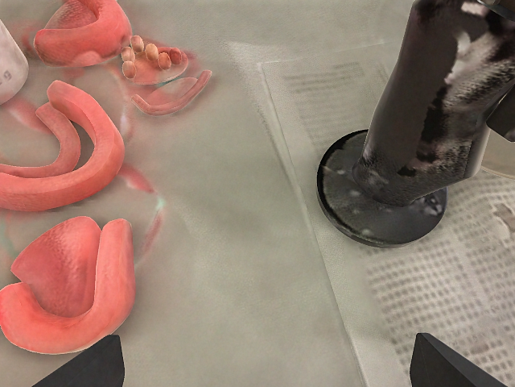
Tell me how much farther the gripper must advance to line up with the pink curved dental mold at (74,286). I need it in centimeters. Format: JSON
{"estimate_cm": 6.1}
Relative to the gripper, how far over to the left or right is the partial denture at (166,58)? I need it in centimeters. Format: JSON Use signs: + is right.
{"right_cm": -5.6}
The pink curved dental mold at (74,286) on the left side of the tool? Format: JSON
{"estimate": true}
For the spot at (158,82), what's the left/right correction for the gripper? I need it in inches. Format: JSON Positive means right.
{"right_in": -2.4}
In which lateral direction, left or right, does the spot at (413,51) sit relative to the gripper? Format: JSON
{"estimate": "right"}
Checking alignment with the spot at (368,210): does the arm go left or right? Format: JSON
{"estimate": "right"}
